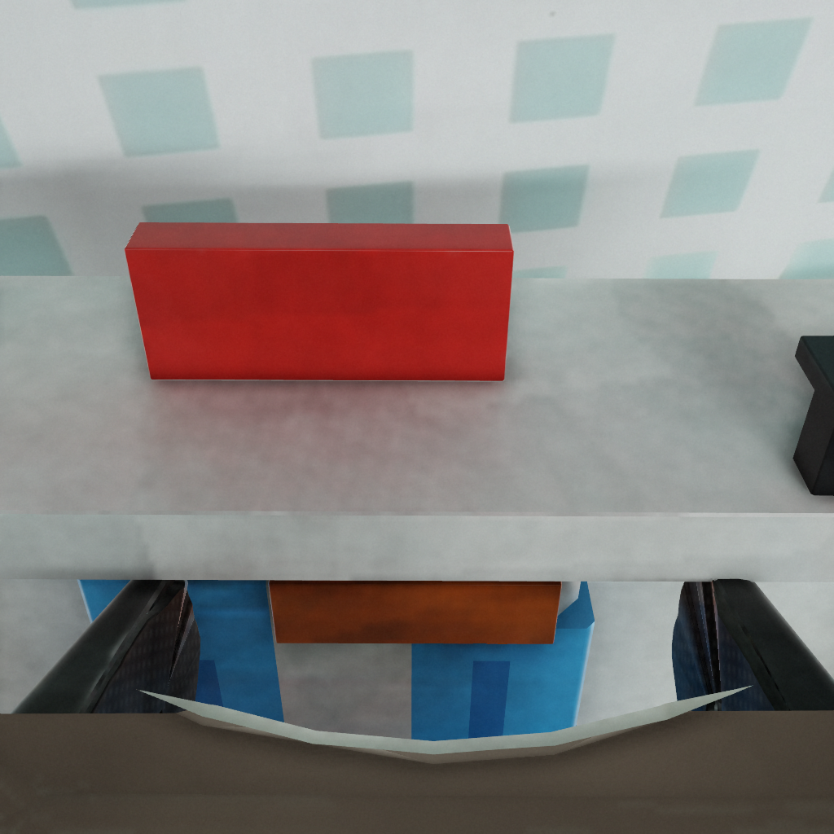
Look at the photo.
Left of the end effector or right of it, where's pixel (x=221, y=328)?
left

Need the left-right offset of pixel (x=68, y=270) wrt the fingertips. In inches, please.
left: 4.8

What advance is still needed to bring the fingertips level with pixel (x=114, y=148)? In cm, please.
20.0

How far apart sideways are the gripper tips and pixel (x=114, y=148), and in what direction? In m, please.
left: 0.093

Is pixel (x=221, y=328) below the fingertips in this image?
no

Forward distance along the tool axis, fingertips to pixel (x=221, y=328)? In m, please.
0.021

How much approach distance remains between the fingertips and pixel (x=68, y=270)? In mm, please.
212

